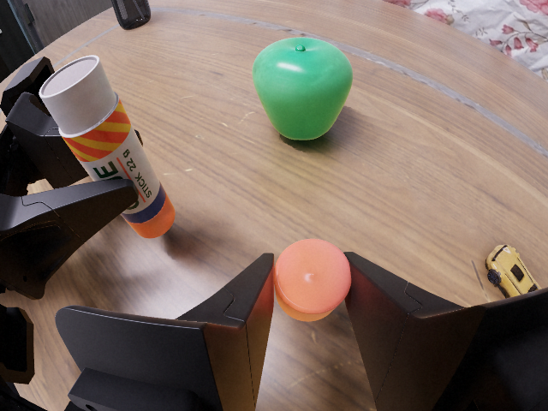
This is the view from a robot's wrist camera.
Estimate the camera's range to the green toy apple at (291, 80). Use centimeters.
Depth: 15.5 cm.
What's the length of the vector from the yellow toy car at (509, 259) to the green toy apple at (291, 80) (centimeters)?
Around 18.7 cm.
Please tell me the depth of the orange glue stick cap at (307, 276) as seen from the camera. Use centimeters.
About 9.1 cm from the camera.
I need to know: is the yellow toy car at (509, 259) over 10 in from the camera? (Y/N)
N
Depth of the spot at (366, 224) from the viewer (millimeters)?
The camera is 175 mm from the spot at (366, 224).
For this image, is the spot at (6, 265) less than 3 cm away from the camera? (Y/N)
N
